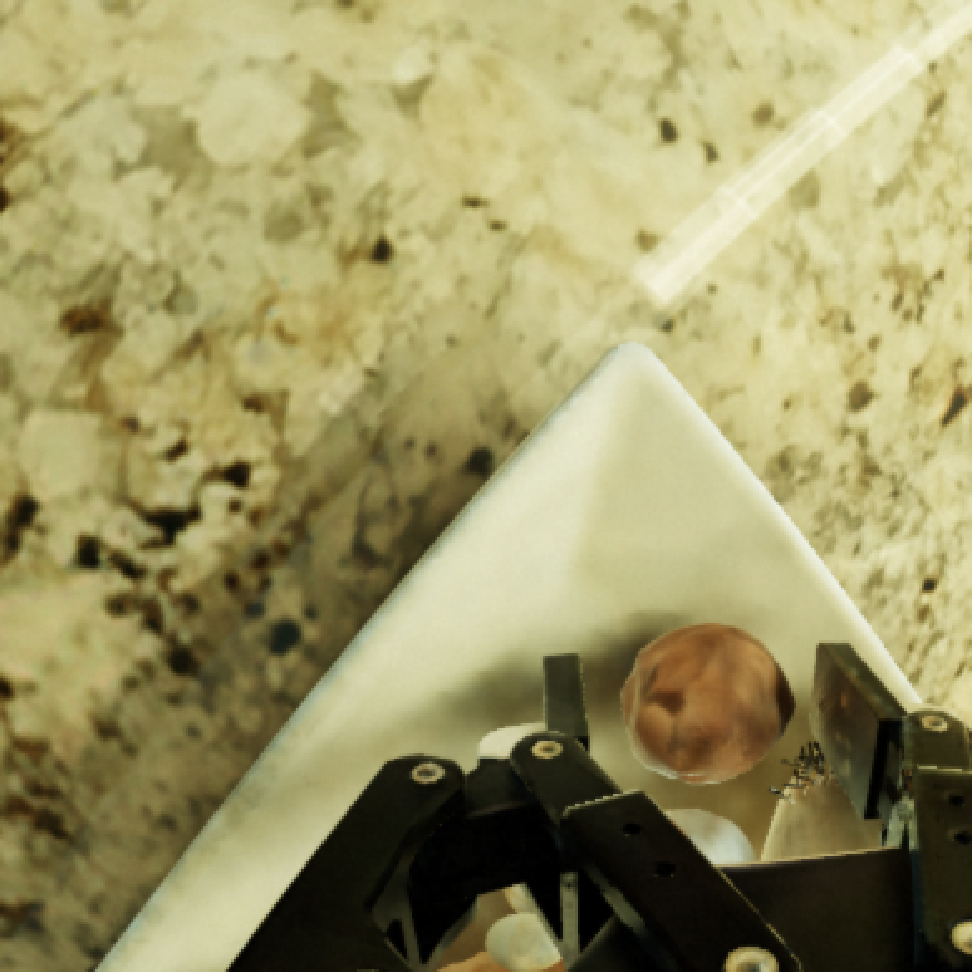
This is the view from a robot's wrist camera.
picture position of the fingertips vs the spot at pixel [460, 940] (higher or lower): Higher.
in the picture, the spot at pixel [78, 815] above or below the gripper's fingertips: Below.
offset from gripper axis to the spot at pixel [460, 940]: 2.2 inches to the left / 3.1 inches down.
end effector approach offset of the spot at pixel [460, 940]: 0.3 inches.
